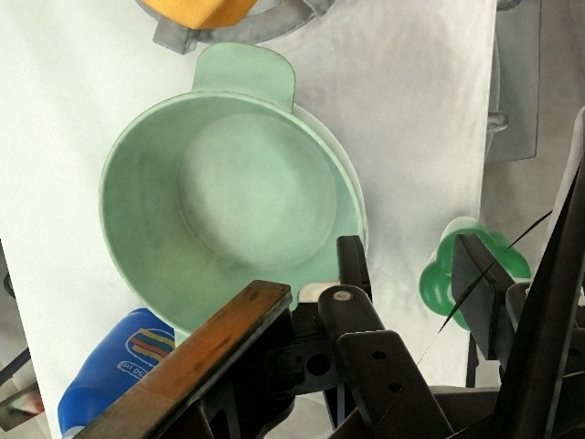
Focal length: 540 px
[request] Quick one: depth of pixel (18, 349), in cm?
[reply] The depth is 155.9 cm.
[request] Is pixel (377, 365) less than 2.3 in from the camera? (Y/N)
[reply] N.
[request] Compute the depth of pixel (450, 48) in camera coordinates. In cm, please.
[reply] 26.1 cm from the camera.
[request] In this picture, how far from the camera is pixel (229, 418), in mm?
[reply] Estimated at 105 mm.
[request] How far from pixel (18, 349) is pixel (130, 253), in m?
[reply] I'd say 1.531 m.
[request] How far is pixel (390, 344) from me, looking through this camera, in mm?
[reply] 98 mm.
